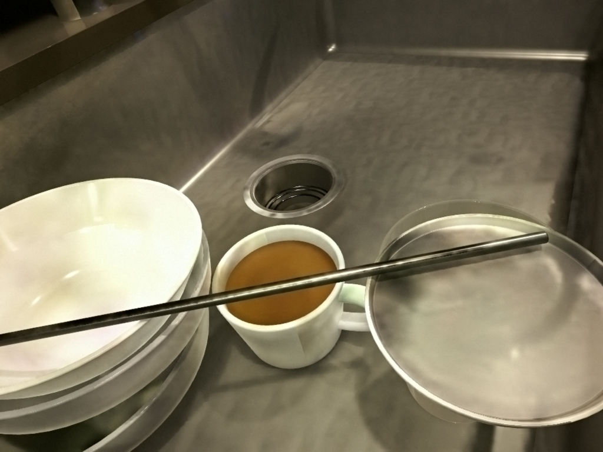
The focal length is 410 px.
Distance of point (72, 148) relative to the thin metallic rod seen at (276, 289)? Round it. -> approx. 11 inches
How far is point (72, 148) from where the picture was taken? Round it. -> approx. 14 inches
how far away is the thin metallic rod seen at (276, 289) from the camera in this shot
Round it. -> approx. 7 inches
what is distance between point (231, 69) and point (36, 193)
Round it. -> approx. 11 inches
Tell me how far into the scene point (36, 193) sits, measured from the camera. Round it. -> approx. 13 inches
